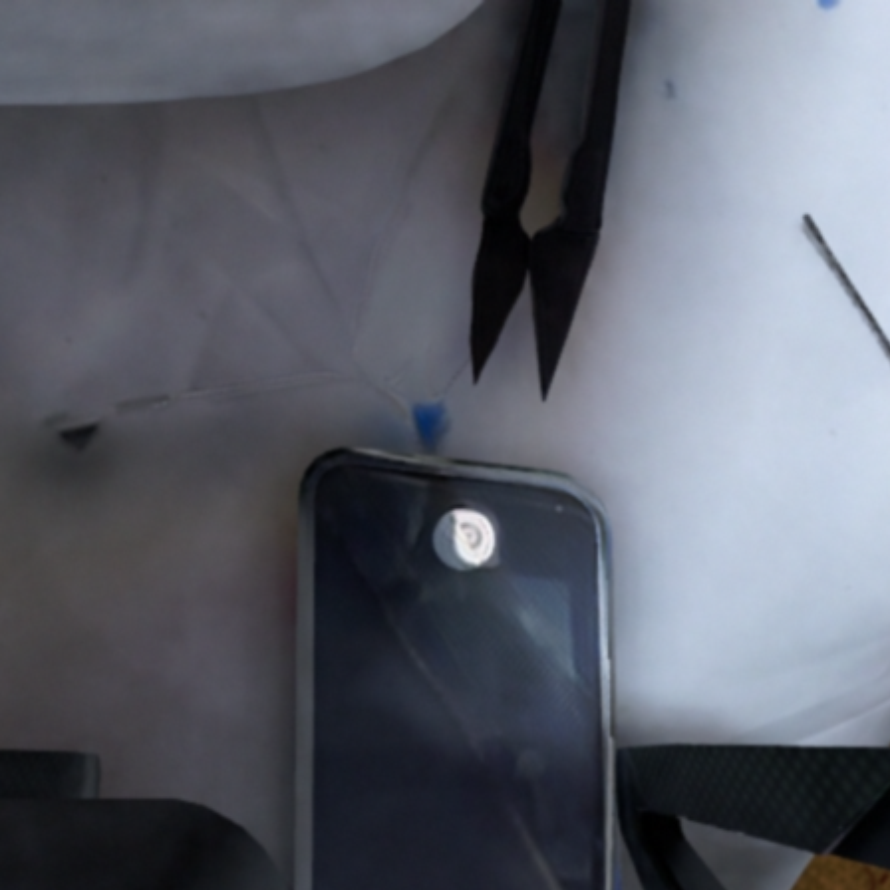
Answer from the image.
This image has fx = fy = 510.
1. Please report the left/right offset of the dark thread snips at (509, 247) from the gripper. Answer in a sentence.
Seen from the wrist camera, the dark thread snips are offset from the fingertips by 3.3 cm right.
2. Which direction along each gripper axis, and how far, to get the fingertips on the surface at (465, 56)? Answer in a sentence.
Measured from the fingertips in gripper coordinates, the surface at (465, 56) lies 2.4 cm right, 16.6 cm up and 1.5 cm forward.
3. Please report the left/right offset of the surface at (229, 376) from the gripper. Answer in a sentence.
Seen from the wrist camera, the surface at (229, 376) is offset from the fingertips by 3.7 cm left.
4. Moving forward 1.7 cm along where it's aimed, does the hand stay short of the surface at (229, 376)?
Yep.
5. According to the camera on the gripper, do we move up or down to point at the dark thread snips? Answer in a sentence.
Aiming the end effector at the dark thread snips requires, in the camera image, a move up.
